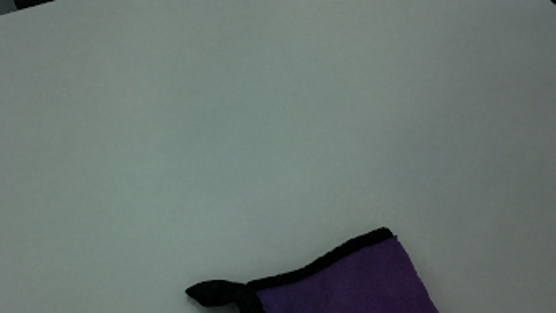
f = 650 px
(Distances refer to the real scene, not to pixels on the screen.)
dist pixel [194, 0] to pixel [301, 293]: 36.4 centimetres
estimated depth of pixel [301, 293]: 38.8 centimetres
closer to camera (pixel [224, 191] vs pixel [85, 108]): pixel [224, 191]
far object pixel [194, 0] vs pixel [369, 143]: pixel [194, 0]
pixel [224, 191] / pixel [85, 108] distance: 16.1 centimetres
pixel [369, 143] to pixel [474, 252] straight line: 11.4 centimetres
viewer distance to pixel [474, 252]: 41.5 centimetres
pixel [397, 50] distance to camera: 56.3 centimetres
